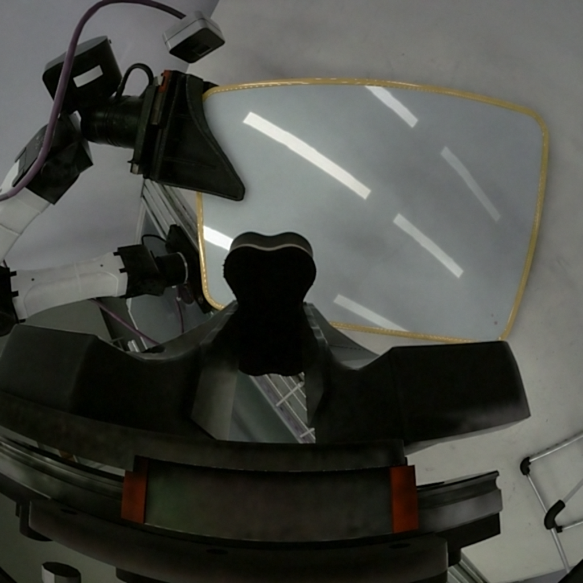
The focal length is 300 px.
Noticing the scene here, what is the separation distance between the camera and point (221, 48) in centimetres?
38.5

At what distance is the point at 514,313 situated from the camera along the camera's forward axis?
213 mm

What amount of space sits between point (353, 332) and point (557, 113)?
0.323 meters

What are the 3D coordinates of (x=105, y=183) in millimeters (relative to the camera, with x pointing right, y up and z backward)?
(-466, 271, -605)

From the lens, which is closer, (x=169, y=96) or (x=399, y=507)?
(x=399, y=507)

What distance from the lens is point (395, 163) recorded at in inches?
7.83

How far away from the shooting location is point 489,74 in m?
0.176

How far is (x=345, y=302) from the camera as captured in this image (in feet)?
0.834

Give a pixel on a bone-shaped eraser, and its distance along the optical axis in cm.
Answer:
(273, 263), 12.0 cm

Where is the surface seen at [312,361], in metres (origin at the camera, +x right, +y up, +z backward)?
(0.007, -0.024, -0.100)

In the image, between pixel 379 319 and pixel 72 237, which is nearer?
pixel 379 319

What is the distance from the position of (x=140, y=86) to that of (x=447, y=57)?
59.8cm

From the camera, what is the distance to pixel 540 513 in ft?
0.650

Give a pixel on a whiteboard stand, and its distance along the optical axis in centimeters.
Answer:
[526,469], 20.9 centimeters

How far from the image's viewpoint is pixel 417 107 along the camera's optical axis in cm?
17.7

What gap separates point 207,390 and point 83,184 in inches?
29.04

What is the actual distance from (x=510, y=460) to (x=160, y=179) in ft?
1.520

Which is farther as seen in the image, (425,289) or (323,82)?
(425,289)

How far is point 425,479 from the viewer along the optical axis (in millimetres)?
311
